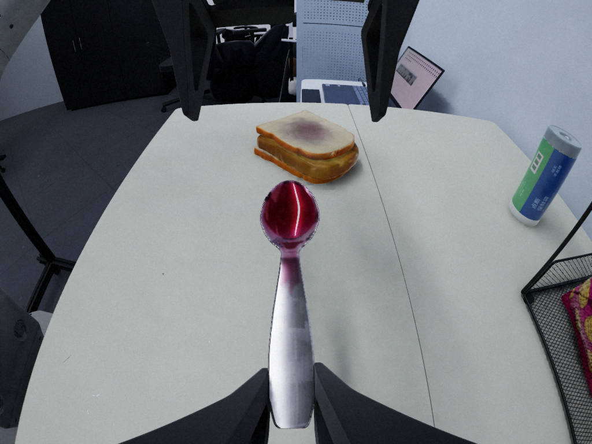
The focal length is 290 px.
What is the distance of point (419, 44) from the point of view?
1070 mm

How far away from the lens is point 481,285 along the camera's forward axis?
0.291m

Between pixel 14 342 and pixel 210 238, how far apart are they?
33.9 cm

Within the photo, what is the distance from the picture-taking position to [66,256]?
124.0 centimetres

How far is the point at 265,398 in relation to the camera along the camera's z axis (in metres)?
0.082

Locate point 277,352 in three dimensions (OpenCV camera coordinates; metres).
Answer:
(-0.007, 0.047, 0.099)

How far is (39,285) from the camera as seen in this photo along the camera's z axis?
0.964 meters

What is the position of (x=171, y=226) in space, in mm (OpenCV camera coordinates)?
(-159, 6, 354)

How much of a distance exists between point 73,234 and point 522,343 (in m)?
1.891

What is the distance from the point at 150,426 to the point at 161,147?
456 millimetres

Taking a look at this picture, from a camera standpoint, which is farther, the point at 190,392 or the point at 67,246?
the point at 67,246

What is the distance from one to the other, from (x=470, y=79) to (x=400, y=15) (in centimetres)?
86.7

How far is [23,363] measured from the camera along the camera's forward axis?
0.261 metres

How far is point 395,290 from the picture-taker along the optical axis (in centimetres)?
29.2

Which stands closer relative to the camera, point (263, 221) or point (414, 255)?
point (263, 221)

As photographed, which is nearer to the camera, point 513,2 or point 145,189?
point 145,189

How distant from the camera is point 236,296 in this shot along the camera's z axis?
28.7cm
